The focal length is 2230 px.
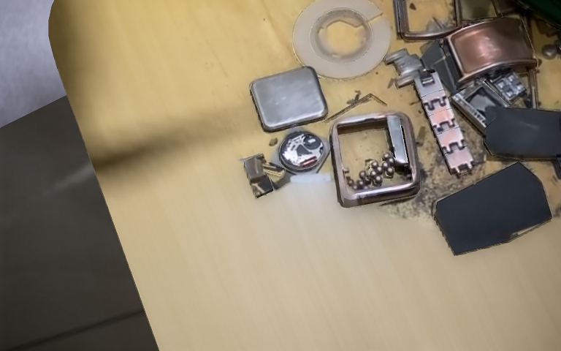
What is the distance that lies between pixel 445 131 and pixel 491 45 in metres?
0.052

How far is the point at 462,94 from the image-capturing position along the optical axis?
110.9 centimetres

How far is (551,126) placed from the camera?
110.0 cm

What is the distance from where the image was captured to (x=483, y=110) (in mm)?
1103

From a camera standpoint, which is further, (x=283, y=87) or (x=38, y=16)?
(x=38, y=16)

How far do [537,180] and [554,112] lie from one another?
4.0 cm

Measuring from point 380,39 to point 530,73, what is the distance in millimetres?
78

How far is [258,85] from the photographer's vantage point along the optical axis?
3.675 feet

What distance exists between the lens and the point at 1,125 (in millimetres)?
1304

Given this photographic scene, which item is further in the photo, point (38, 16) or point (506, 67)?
point (38, 16)

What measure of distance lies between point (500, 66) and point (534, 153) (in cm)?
4.9

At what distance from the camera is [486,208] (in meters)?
1.080

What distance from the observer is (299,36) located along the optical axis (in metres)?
1.135

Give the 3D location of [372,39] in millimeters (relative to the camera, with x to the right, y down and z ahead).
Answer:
(47, -69, 1131)

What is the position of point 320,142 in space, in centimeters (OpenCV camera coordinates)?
(2.0, -1.6, 110.2)

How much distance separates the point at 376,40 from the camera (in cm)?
113.1

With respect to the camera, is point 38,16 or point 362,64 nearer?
point 362,64
